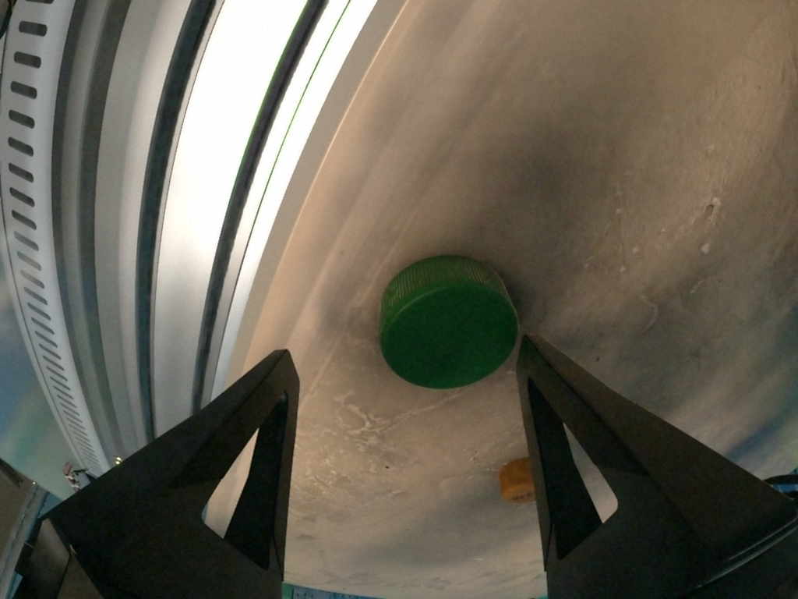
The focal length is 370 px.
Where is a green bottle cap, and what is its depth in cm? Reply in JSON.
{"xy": [432, 318], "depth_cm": 9.5}
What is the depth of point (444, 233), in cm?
9.9
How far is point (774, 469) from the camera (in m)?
0.26
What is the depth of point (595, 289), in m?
0.11
